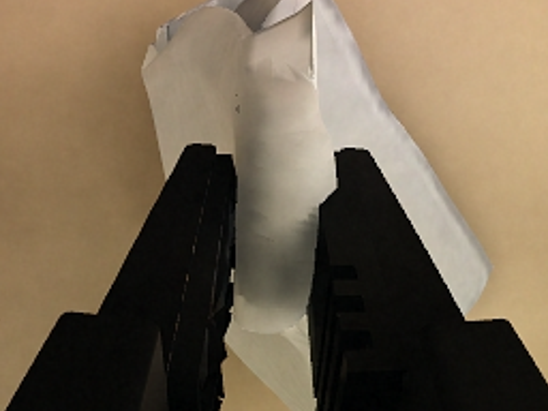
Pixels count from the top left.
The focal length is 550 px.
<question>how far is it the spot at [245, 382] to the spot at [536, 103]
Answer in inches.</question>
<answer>6.6in.</answer>
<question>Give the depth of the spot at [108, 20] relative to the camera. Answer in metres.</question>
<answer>0.188m.</answer>
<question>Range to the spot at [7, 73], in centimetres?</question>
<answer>19.2cm.</answer>
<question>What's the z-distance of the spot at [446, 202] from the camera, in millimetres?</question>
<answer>200mm.</answer>
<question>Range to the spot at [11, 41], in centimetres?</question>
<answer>18.8cm.</answer>
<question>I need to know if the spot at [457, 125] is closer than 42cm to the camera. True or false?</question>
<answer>True.</answer>
